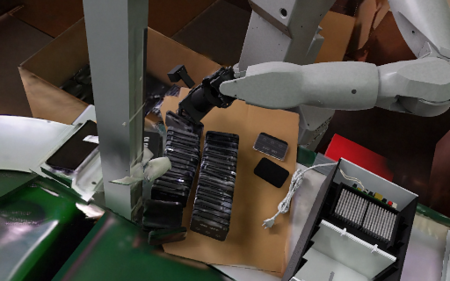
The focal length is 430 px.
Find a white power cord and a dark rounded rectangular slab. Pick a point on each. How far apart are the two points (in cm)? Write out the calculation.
White power cord: pixel (285, 205), depth ≈ 105.9 cm
Dark rounded rectangular slab: pixel (175, 150), depth ≈ 104.6 cm
Offset in the image plane ≈ 30.4 cm
Depth offset = 105.9 - 104.6 = 1.3 cm
Straight-line distance = √(offset in the image plane² + depth offset²) = √(30.4² + 1.3²) = 30.4 cm
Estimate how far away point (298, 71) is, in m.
0.895
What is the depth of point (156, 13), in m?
2.624
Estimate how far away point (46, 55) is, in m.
1.400
